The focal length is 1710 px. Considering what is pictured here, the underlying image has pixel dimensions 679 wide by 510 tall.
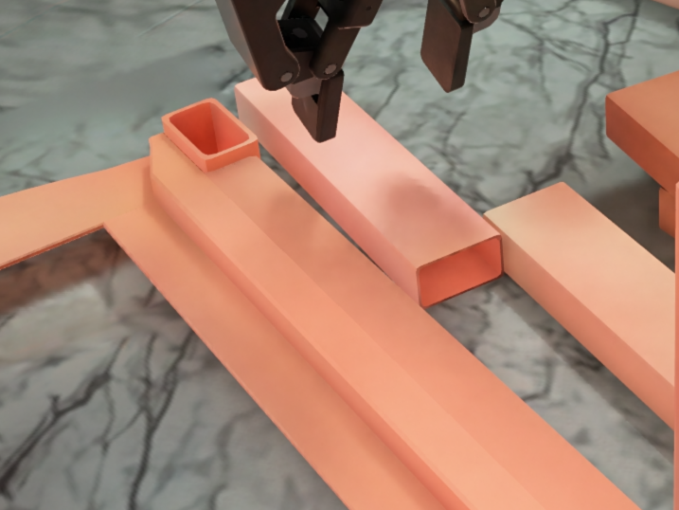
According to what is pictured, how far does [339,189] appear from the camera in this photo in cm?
65.3

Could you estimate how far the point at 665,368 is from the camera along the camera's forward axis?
0.550 metres

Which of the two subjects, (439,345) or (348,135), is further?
(348,135)

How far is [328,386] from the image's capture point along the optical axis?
1.831 ft

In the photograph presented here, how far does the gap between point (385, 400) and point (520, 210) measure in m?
0.127

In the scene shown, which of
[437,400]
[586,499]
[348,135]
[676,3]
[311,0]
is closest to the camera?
[586,499]

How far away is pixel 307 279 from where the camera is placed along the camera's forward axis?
585mm

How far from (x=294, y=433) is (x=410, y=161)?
0.518 ft

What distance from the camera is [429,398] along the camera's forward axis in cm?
52.9

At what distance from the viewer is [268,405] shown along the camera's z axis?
21.80 inches

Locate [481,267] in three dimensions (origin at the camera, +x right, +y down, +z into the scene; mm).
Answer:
(53, 5, 634)

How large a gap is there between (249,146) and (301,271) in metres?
0.079

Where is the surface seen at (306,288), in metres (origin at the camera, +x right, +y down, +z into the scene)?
(-0.011, 0.011, 0.581)

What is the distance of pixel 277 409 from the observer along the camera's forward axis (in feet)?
1.809

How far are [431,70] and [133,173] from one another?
5.02 inches

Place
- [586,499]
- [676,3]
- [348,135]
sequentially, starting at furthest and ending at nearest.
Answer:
[676,3] > [348,135] > [586,499]

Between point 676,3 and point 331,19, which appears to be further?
point 676,3

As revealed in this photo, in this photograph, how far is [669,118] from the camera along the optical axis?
0.630m

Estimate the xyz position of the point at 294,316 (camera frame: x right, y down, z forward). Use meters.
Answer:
(-0.015, 0.020, 0.569)

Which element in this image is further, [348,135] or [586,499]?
[348,135]

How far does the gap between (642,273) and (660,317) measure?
0.025 meters

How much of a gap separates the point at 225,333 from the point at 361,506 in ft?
0.325

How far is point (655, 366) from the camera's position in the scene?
55.2 centimetres
